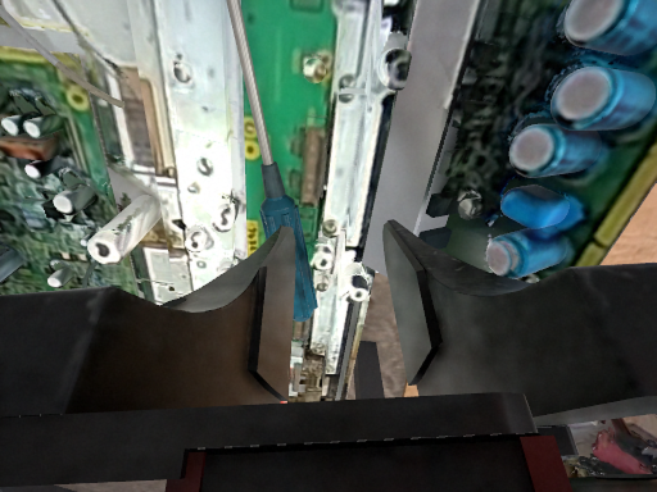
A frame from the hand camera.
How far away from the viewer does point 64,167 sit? 178 mm
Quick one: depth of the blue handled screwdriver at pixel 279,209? 180 mm
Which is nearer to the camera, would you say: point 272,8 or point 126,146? point 272,8
